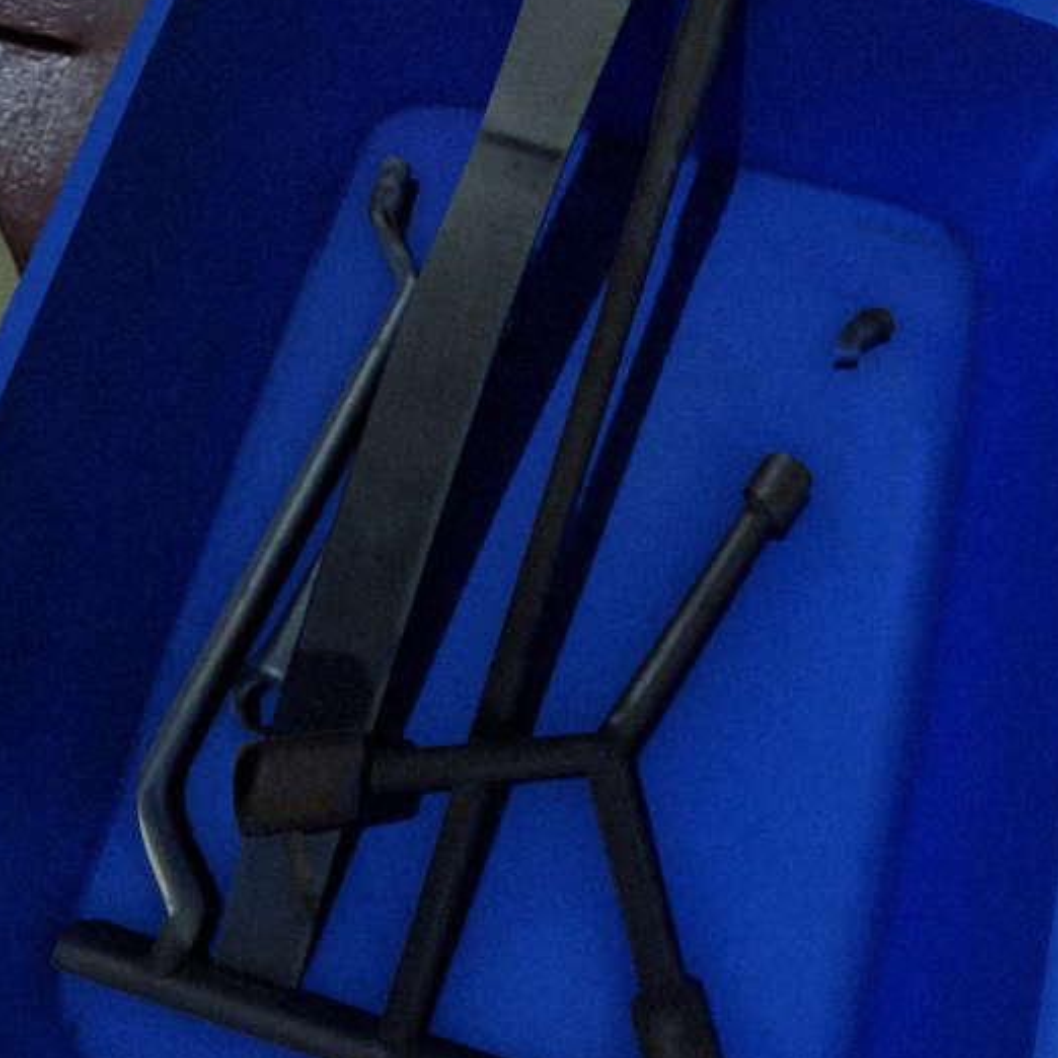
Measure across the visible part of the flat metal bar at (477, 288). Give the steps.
Actual span ≈ 2.6 cm
Edge pixels: (421, 268), (514, 301)
Span in the image = sqrt((514 - 421)^2 + (301 - 268)^2) = 99 px
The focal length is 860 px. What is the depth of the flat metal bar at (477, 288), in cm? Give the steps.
Depth = focal length * actual span / span in the image = 860 * 2.6 / 99 = 22.6 cm
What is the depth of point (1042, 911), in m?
0.164
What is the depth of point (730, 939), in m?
0.232
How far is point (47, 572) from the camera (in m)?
0.208
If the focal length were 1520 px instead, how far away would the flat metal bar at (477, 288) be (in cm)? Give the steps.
Depth = focal length * actual span / span in the image = 1520 * 2.6 / 99 = 39.9 cm
